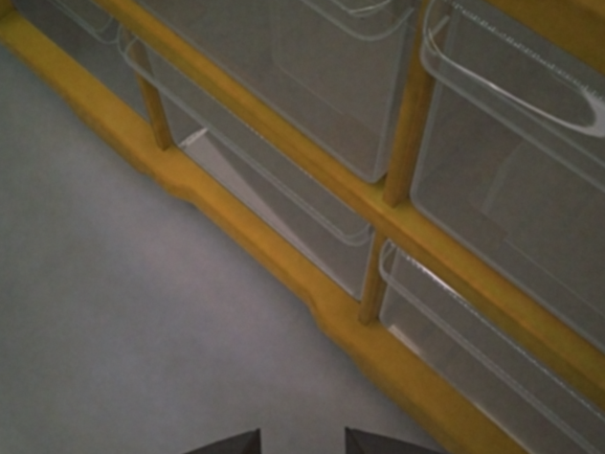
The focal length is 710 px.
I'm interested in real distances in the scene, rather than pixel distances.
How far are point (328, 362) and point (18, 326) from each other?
0.441 feet

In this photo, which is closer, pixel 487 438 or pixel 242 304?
pixel 487 438

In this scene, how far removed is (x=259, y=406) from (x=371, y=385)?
0.047 m

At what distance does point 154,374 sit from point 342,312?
0.273ft

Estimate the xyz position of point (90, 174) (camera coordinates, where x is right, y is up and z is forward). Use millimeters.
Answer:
(-102, 25, 341)

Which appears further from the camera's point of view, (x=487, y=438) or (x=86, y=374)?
(x=86, y=374)

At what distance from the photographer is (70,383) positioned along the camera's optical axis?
0.962ft

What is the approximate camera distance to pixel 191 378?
29.4 centimetres

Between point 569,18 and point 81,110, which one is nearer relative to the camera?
point 569,18

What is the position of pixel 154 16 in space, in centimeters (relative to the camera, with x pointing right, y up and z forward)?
(-4.8, 6.8, 23.0)

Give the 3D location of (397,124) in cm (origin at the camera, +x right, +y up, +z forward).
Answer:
(2.2, 2.4, 16.6)

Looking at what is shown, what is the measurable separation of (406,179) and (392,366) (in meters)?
0.109

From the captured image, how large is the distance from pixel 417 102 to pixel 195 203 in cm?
17.9

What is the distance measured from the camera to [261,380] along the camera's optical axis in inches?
11.57

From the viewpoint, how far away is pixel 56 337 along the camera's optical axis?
0.302m

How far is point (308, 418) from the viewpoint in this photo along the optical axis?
287mm

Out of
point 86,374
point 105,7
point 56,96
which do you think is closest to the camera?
point 105,7

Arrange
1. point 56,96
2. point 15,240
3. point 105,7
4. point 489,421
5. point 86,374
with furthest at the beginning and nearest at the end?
point 56,96, point 15,240, point 86,374, point 489,421, point 105,7

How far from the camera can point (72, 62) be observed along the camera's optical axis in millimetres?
343

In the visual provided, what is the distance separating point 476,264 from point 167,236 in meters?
0.175

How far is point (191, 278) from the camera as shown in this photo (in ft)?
1.036

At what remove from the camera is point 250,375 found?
0.295 meters

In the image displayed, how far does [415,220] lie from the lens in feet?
0.639
